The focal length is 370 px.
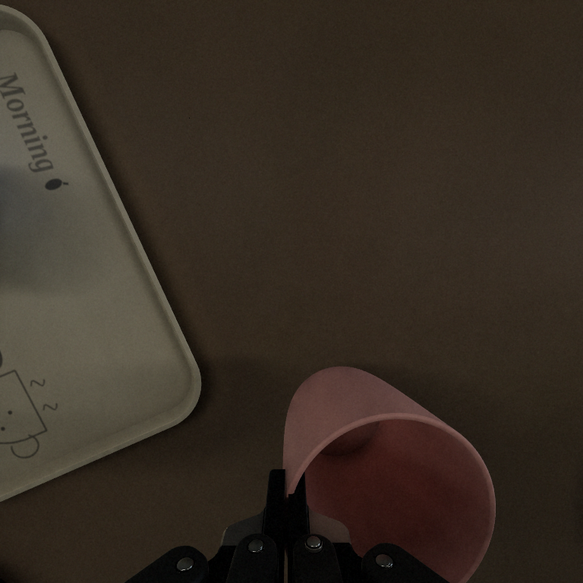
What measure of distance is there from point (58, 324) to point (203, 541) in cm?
20.4

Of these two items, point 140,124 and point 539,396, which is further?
point 539,396

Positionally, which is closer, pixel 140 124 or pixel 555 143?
pixel 140 124

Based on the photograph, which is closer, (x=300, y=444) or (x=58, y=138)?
(x=300, y=444)

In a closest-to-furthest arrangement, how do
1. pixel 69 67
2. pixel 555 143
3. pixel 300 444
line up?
1. pixel 300 444
2. pixel 69 67
3. pixel 555 143

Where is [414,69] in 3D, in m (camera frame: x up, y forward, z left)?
(0.167, 0.276, -0.093)

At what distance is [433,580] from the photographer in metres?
0.09

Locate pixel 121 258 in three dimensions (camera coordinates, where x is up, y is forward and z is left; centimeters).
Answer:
(2.4, 26.6, 12.4)

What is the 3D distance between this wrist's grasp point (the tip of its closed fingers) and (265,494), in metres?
0.17

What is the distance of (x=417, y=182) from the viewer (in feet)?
0.93

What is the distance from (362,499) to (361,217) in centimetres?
18.9

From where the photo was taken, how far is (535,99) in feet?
0.94

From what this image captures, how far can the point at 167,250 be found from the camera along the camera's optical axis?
0.27 m

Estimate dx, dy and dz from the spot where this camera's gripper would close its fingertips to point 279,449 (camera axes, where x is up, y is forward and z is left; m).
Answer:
(-0.045, 0.145, 0.008)

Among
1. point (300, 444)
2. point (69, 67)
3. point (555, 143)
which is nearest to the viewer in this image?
point (300, 444)

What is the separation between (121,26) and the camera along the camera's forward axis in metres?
0.26

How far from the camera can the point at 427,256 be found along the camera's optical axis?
289 mm

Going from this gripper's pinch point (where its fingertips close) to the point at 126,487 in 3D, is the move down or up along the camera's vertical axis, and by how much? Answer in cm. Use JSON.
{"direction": "down", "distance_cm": 7.1}

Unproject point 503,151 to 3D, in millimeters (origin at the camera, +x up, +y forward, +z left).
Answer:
(110, 287, -166)

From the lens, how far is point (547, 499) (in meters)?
0.32

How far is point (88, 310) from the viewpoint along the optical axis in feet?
0.88

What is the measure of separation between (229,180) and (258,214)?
0.106 feet

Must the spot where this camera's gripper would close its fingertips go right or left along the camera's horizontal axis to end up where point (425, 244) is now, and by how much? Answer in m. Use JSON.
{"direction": "right", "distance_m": 0.107}

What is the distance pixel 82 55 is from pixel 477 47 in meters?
0.29

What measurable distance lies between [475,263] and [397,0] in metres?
0.20

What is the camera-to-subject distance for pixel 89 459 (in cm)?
26.3

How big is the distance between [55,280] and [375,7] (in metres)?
0.31
